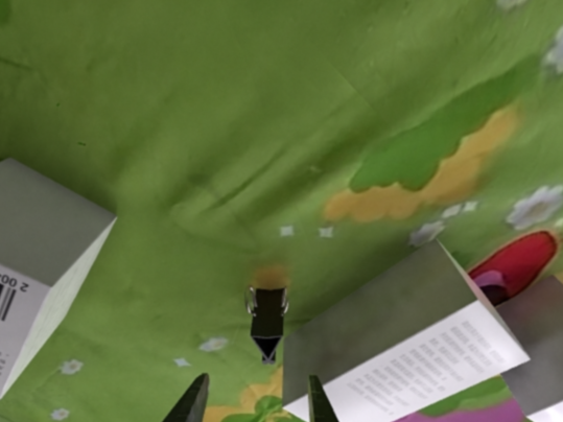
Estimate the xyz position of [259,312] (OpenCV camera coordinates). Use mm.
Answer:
(-8, 41, 127)

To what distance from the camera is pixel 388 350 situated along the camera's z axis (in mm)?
106

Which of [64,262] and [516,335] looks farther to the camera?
[516,335]

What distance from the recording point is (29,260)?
0.297 ft

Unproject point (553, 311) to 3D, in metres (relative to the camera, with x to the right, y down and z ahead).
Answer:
(0.105, 0.039, 0.122)

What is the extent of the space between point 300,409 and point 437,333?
0.061 m

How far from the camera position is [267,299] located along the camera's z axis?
0.134m

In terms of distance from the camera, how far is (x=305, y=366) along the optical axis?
0.128m

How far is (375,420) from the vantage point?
0.125m

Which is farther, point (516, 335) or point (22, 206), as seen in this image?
point (516, 335)

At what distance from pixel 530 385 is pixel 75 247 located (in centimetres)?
16.2

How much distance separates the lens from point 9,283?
8.8 centimetres

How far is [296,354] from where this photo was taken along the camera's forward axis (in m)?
0.138

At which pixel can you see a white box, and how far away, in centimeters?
[17,266], 8.7 centimeters

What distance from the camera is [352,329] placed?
123 mm

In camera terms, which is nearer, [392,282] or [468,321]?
[468,321]

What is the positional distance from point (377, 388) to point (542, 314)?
0.237ft

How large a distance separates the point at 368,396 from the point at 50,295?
0.361ft

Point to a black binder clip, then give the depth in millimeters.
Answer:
(262, 312), 127 millimeters
